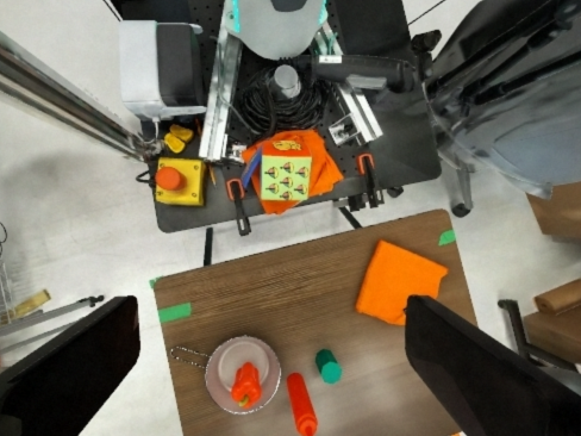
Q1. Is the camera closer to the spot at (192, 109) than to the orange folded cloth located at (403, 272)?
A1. yes

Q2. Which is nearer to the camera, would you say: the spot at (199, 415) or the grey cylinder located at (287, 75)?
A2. the grey cylinder located at (287, 75)

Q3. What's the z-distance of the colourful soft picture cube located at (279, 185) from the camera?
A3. 0.349 m

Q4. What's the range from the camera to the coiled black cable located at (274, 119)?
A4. 0.381 m

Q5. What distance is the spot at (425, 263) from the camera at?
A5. 0.490 m

